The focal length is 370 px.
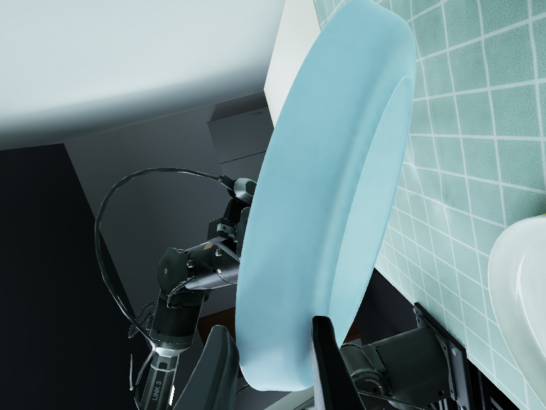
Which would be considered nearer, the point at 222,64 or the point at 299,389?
the point at 299,389

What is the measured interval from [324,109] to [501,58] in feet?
0.772

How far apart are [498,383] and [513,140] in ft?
0.924

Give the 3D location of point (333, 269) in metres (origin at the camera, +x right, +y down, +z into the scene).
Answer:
(0.020, 0.021, 0.121)

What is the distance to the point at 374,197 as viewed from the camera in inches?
6.60

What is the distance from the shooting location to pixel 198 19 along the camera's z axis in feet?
3.066

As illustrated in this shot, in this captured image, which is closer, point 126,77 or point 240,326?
point 240,326

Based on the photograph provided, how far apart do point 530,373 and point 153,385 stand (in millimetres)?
416

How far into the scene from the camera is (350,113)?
0.343ft

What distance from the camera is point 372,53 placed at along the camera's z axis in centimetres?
11.3

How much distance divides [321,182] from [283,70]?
45.05 inches

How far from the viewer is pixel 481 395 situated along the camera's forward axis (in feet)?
1.596

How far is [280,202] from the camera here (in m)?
0.101

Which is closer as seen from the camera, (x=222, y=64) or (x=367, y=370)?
(x=367, y=370)

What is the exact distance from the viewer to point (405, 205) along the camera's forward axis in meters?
0.511

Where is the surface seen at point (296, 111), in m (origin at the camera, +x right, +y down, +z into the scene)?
(0.007, -0.026, 0.103)

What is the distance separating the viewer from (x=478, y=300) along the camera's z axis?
0.388 m
